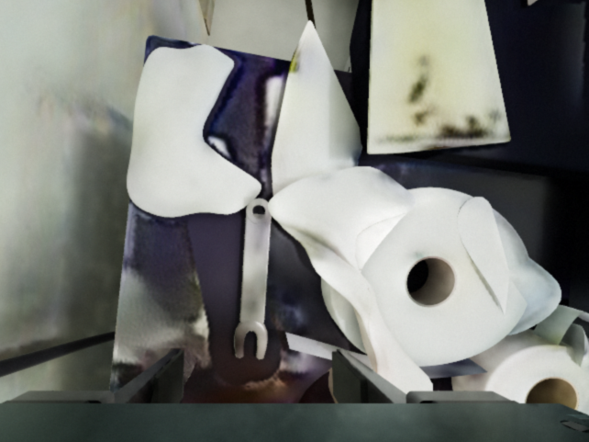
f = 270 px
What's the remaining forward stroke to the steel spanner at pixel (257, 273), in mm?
56 millimetres.
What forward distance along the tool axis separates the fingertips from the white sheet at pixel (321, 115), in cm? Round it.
3 centimetres.
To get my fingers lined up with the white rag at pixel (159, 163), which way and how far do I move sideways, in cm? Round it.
7 centimetres left.
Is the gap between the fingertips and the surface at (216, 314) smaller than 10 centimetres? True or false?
True.
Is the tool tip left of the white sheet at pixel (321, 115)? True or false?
True.
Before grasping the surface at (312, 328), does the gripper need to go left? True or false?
False.
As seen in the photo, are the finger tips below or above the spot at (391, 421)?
Above.
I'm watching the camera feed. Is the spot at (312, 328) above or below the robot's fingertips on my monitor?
Above.
